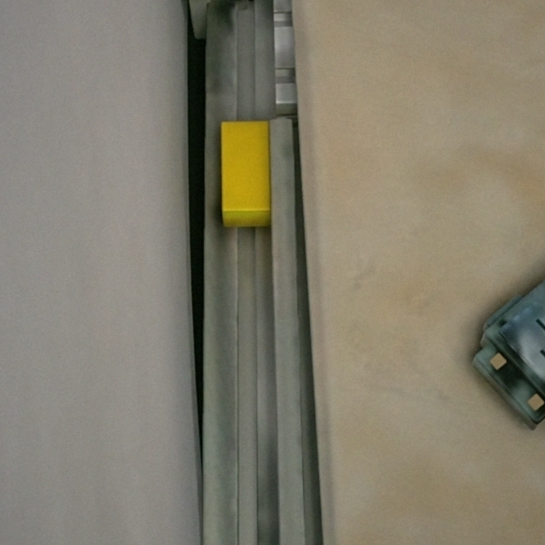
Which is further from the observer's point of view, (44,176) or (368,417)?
(368,417)

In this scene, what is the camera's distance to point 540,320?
1.701ft

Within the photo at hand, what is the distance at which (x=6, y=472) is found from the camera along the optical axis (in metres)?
0.233

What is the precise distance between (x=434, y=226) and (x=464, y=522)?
128mm

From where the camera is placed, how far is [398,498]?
514 millimetres

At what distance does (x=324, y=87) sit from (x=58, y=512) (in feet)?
1.104

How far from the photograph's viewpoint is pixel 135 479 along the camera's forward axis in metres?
0.386

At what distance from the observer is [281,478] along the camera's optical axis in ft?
1.739

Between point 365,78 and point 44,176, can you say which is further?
point 365,78

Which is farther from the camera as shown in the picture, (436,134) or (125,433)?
(436,134)

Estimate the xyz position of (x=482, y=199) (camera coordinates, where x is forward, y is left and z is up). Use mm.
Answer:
(556, -93, 32)

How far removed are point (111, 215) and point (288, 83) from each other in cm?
22.5

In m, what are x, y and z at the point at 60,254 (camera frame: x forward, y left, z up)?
(0.300, 0.050, 0.004)

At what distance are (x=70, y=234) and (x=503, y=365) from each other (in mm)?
254

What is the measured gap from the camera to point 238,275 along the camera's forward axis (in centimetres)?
58.9

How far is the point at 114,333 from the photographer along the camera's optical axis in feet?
1.216

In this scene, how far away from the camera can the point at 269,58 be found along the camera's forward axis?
62.4 cm
